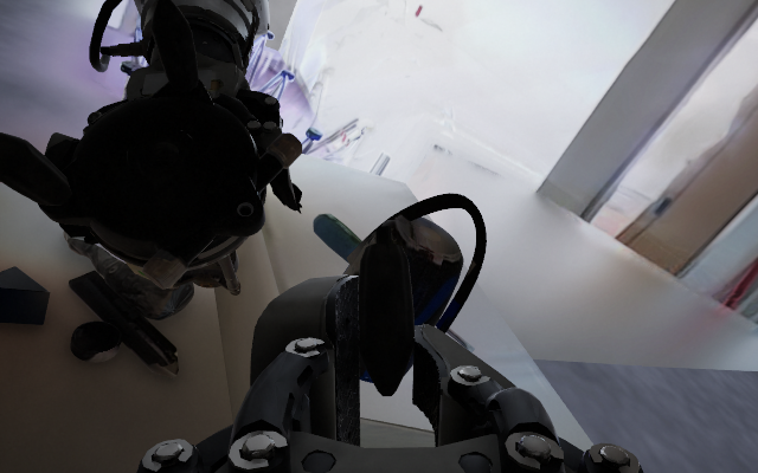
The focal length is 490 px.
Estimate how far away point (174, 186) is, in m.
0.238
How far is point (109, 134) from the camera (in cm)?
24.8
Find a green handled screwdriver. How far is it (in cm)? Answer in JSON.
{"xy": [326, 226], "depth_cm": 53.5}
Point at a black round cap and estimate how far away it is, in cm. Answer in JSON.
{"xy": [89, 341], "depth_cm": 47.9}
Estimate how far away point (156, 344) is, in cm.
50.7
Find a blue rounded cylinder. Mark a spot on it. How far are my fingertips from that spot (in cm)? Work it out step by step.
Where the fingertips would meet: at (385, 340), depth ≈ 16.5 cm
Blue rounded cylinder: at (422, 245), depth ≈ 36.7 cm
Ahead = object depth − fingertip depth = 36.7 − 16.5 = 20.2 cm
Right of the fingertips ≈ 3.0 cm
Down from the fingertips ≈ -2.9 cm
Distance = √(ahead² + right² + down²) = √(20.2² + 3.0² + (-2.9)²) = 20.6 cm
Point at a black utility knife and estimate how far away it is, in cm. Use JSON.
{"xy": [129, 323], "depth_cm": 51.3}
